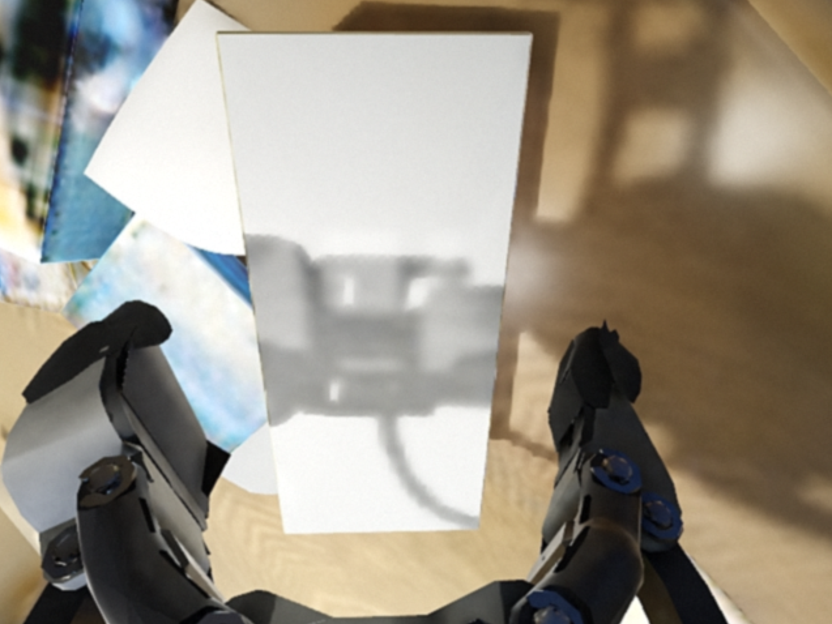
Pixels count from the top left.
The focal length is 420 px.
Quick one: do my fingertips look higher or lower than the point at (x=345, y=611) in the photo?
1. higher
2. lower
1
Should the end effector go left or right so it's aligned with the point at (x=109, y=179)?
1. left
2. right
1
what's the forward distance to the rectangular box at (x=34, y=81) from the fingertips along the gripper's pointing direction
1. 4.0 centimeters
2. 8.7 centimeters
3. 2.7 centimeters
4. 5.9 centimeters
2
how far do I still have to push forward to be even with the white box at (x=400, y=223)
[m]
0.009 meters
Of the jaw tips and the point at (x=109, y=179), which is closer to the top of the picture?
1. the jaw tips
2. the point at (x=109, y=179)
2
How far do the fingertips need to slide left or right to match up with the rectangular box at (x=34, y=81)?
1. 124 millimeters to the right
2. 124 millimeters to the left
2
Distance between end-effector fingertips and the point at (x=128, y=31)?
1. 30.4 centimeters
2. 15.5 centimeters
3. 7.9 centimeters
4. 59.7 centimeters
2
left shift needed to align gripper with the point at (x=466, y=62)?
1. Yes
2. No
2
